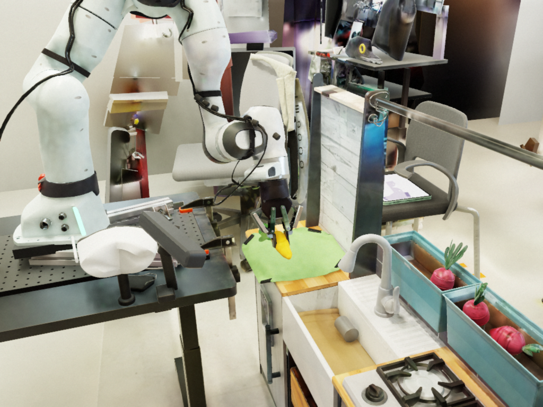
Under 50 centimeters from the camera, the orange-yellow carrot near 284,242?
no
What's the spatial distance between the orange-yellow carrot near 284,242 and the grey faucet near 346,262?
17 centimeters
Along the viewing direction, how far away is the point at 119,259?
102 centimeters
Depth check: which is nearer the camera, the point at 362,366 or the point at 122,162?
the point at 362,366
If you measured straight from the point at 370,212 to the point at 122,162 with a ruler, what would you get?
170 centimeters
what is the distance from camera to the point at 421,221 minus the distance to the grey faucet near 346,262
169 centimeters
